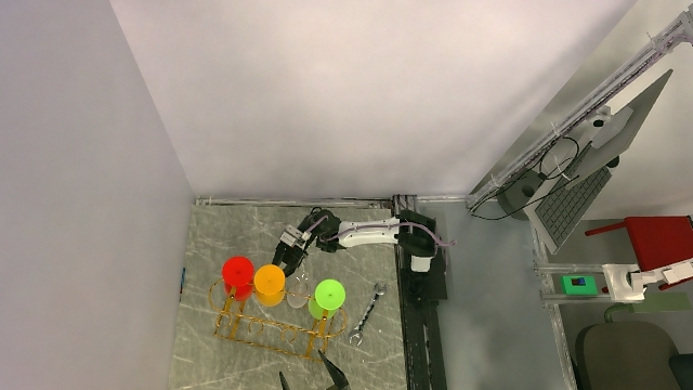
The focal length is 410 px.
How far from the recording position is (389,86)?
976 mm

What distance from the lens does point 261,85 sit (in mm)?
930

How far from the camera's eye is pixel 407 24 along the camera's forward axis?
0.817m

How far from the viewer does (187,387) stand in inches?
46.80

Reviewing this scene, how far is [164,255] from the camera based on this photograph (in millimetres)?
1082

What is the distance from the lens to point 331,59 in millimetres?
878

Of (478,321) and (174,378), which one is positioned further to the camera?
(478,321)

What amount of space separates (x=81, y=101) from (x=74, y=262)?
238mm

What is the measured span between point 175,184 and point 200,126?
22.3 cm

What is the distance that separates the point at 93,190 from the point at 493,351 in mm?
1257

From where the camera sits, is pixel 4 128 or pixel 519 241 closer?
pixel 4 128

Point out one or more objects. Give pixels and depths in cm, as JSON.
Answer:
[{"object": "yellow wine glass", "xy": [270, 281], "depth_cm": 101.6}, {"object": "green wine glass", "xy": [325, 296], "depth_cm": 101.9}, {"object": "gold wine glass rack", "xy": [230, 298], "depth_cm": 98.5}, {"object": "clear wine glass", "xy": [301, 280], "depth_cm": 102.3}, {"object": "silver wrench", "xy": [362, 323], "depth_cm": 132.9}]

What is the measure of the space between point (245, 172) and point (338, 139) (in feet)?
1.128

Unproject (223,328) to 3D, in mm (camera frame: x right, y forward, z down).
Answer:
(-377, 1265, 411)

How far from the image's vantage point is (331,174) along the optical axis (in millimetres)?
1372

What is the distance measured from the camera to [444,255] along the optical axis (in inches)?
57.95

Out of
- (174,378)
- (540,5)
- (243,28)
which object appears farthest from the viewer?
(174,378)

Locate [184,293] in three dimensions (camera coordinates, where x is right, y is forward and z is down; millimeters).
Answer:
(-506, 1287, 306)
